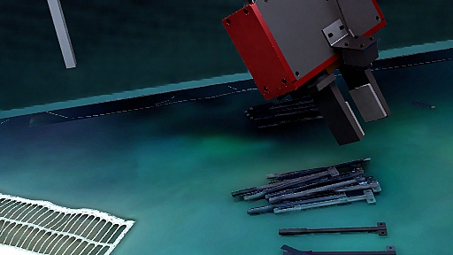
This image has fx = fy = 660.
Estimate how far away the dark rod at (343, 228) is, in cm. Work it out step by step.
True size: about 9.2 cm
Endpoints: (279, 228), (386, 228)
Size in pixels = 386 - 279 = 107 px
Depth = focal length * true size / size in pixels = 660 * 9.2 / 107 = 56.7 cm
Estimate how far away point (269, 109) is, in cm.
76.9
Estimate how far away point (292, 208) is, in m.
0.609
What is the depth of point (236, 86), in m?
0.835
